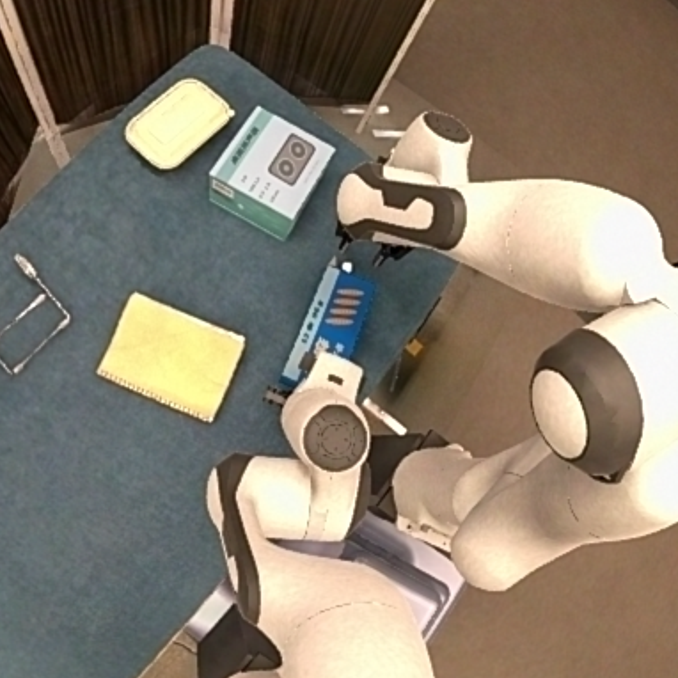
Quick one: depth of the lidded container @ (x=169, y=116)?
93.8 centimetres

Is it the white teal product box @ (x=263, y=160) or the wire stand @ (x=27, y=268) that's farther from the camera?
the white teal product box

Not the pixel distance, the real one: how far is the surface at (x=332, y=645) from the surface at (x=256, y=462)?
29.5 centimetres

distance from camera to the surface at (x=222, y=25)?
131.0 centimetres

